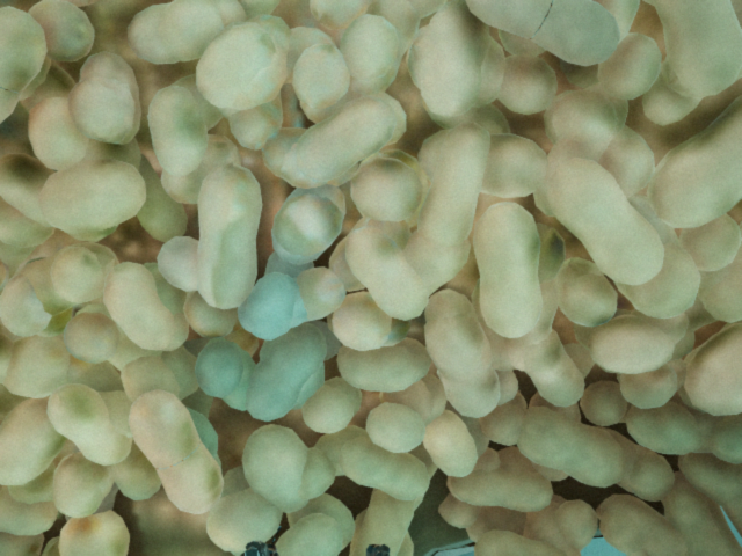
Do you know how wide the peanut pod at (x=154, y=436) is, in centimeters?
1.3 cm.
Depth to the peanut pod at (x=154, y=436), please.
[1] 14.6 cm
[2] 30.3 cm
1
